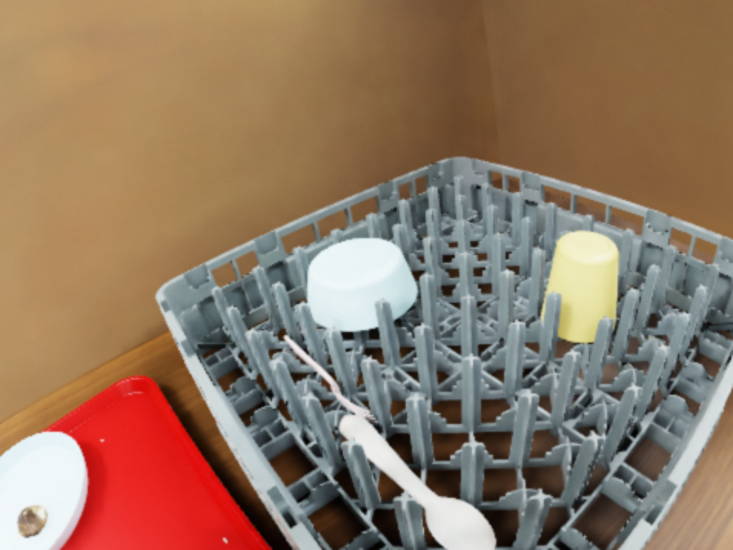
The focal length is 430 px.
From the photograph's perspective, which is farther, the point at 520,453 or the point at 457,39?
the point at 457,39

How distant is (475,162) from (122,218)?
0.511 meters

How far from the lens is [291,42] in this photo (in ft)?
1.729

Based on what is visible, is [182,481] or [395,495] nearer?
[395,495]

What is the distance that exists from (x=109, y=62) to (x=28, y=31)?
0.118m

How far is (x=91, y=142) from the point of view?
1.424ft

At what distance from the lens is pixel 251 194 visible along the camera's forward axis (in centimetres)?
57.6

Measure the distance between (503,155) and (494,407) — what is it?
584 mm

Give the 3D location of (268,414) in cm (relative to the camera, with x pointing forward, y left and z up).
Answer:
(37.0, 9.0, -12.5)

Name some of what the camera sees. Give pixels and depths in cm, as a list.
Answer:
- gray dishwasher rack (469,188): 65.7 cm
- white spoon (443,521): 24.1 cm
- light blue plate (11,489): 33.1 cm
- white fork (329,380): 37.4 cm

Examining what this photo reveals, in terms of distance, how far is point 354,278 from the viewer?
0.404 meters

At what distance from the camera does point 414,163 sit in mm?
707

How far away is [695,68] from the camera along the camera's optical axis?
409 mm

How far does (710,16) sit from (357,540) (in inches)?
26.91

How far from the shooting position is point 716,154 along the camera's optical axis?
1.425 feet

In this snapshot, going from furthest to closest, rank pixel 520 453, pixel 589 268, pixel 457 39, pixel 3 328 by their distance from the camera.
pixel 457 39 > pixel 3 328 > pixel 589 268 > pixel 520 453

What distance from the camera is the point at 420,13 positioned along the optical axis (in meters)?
0.611

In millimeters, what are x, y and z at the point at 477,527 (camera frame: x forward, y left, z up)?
(233, -71, -158)
